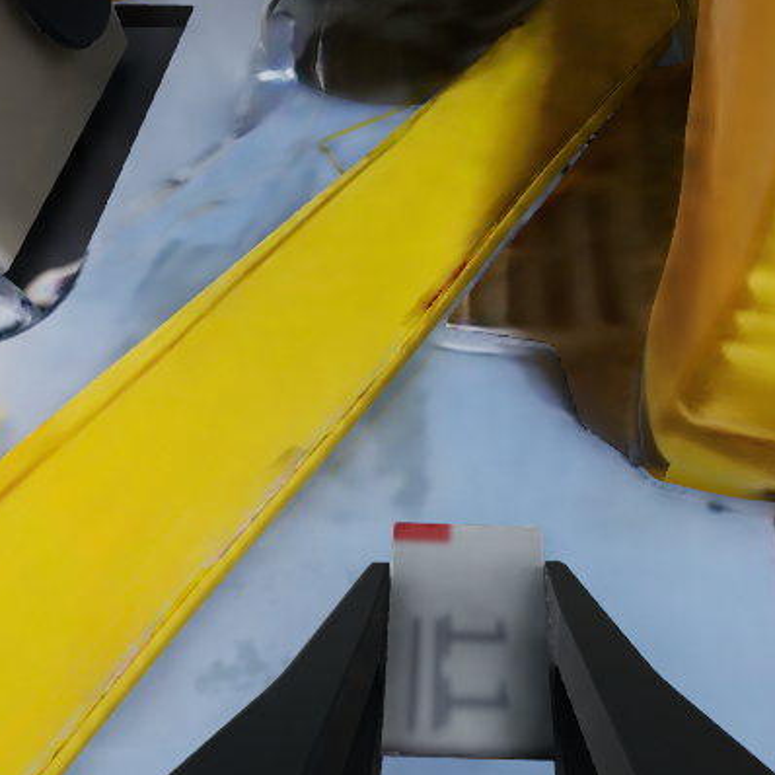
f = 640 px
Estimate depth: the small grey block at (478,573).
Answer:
roughly 105 millimetres
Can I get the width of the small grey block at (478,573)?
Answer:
roughly 25 millimetres
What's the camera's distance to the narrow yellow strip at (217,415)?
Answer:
roughly 183 millimetres
